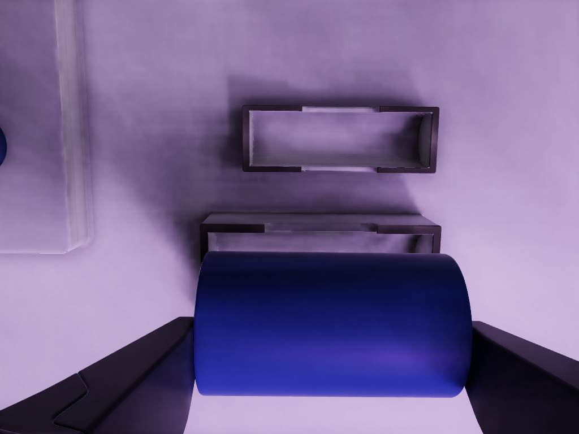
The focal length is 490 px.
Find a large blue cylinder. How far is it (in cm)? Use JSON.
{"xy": [247, 299], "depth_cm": 10.2}
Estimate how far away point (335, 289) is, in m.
0.104
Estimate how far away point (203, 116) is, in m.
0.149
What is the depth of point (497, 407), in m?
0.092
